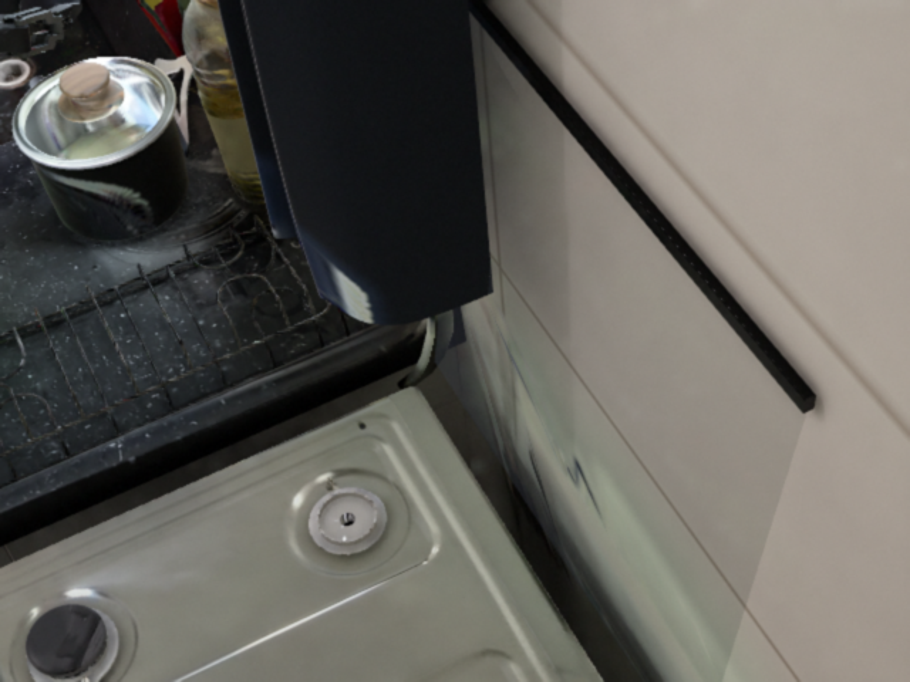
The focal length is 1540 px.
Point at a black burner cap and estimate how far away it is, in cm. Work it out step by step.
Position in the image: (61, 631)
Endpoints: (37, 669), (95, 611)
Apparent span = √((95 - 37)² + (669 - 611)²) = 82 px
True span ≈ 7.0 cm
Depth = focal length × true span / apparent span = 1540 × 7.0 / 82 = 131.5 cm
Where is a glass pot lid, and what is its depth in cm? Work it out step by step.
Position in the image: (84, 112)
Endpoints: (12, 133), (176, 92)
Apparent span = √((176 - 12)² + (133 - 92)²) = 169 px
True span ≈ 17.4 cm
Depth = focal length × true span / apparent span = 1540 × 17.4 / 169 = 158.6 cm
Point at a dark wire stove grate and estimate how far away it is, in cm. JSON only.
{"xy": [29, 432], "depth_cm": 147.2}
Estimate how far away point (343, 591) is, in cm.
137.6
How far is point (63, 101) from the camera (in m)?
1.61
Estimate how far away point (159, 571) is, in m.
1.40
